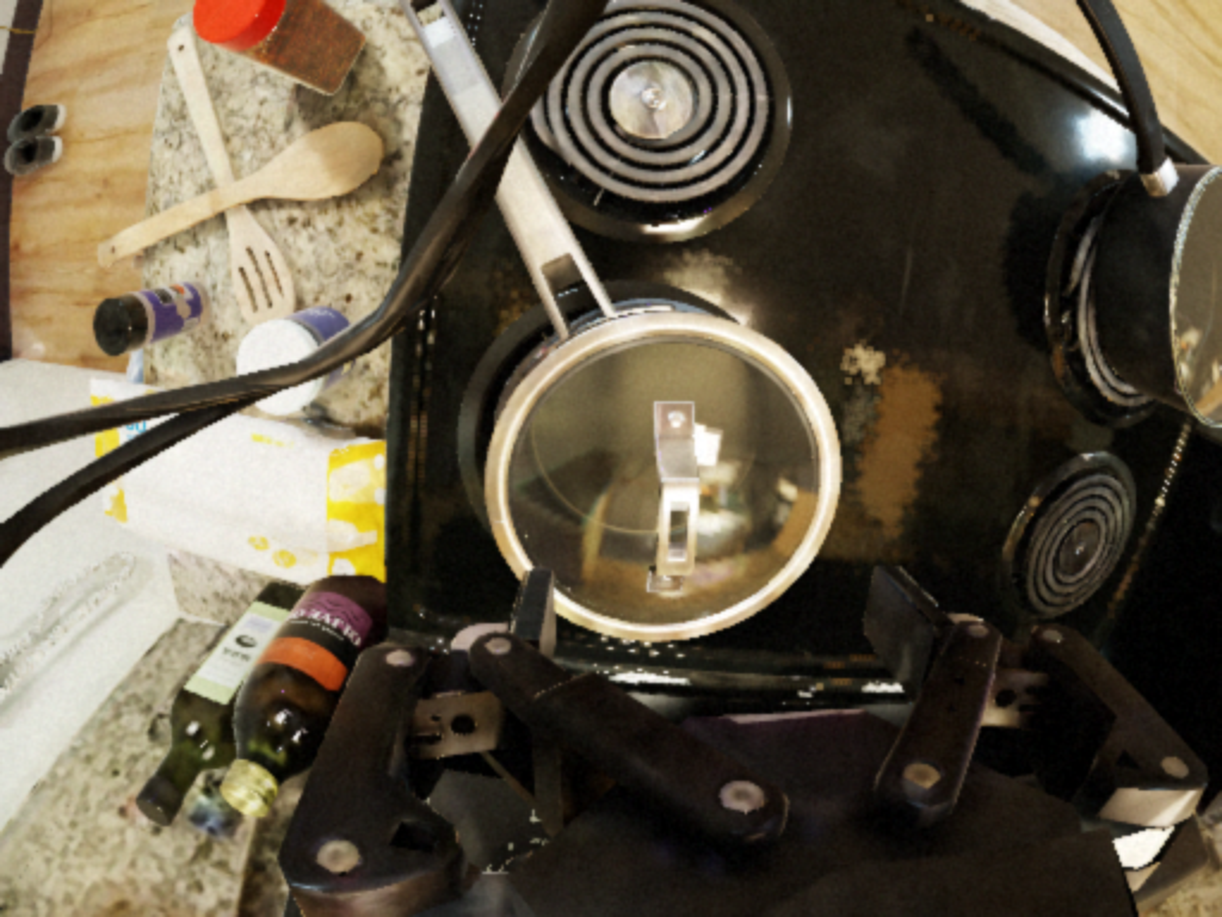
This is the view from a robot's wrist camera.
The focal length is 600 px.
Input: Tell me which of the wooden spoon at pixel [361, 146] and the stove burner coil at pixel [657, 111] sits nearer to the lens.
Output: stove burner coil
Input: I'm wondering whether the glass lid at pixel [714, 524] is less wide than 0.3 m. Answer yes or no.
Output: yes
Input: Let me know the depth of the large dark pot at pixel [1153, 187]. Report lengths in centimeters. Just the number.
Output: 27.2
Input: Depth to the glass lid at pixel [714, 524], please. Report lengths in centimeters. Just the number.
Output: 28.5
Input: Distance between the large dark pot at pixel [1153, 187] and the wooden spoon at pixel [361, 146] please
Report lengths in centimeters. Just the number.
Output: 58.4
